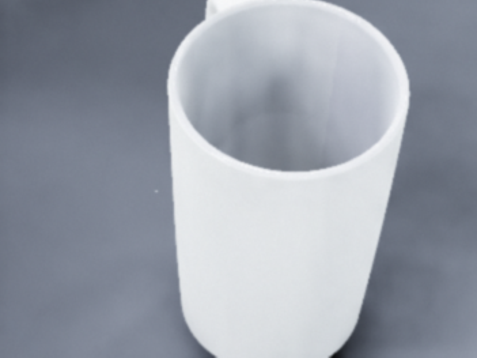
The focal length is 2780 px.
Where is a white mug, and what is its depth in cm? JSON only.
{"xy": [286, 106], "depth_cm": 104.0}
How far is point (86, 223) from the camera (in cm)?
109.1
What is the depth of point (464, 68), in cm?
115.8
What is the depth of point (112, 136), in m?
1.121
